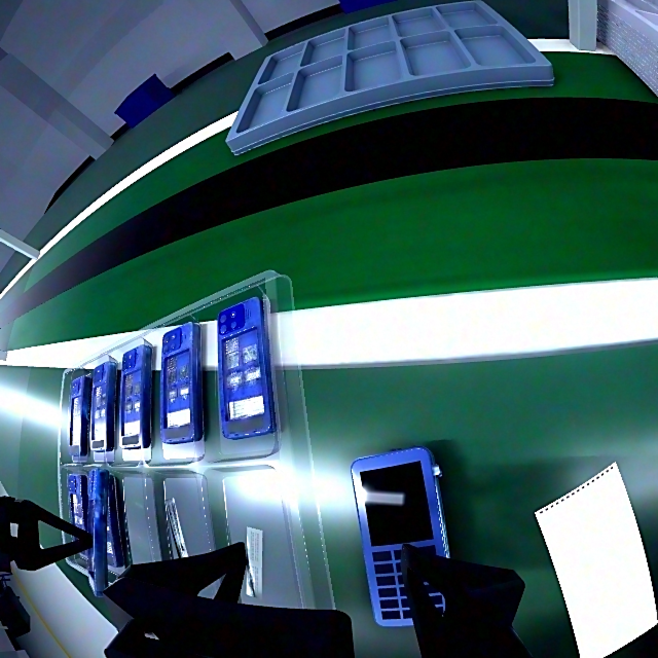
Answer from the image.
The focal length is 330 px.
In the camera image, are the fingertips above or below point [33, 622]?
above
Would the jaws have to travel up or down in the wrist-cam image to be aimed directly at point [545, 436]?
up
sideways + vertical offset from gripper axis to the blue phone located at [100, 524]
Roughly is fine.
left: 20 cm, down: 6 cm
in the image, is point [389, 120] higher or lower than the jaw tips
higher
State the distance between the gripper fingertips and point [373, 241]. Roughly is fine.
~25 cm
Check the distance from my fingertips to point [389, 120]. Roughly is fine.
~43 cm
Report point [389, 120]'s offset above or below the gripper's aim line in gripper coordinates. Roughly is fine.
up: 39 cm
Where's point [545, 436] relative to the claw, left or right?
right
